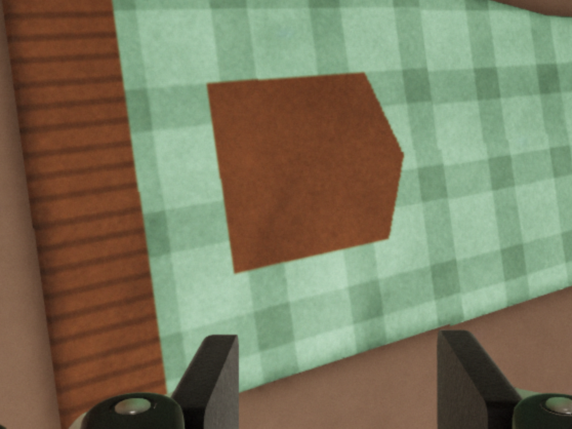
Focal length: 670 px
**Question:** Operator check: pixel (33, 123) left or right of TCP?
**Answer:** left

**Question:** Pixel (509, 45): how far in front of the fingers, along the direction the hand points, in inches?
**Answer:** 7.1 inches

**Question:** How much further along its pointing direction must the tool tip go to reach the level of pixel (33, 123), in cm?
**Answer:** 7.5 centimetres

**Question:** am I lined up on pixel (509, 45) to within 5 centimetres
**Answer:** no

